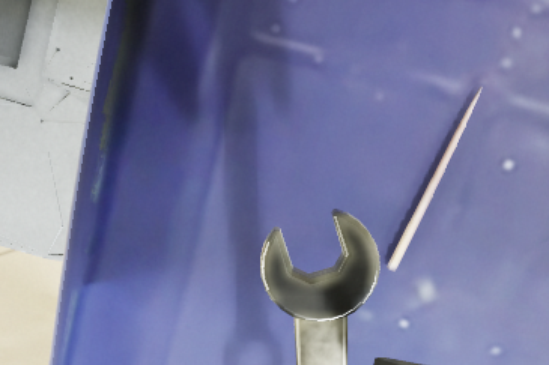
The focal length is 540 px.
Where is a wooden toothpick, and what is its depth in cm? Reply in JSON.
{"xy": [418, 212], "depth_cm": 15.2}
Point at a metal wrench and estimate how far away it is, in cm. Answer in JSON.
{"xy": [316, 302], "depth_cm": 10.1}
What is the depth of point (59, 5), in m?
0.540
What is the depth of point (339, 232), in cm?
9.8
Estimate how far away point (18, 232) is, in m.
0.578
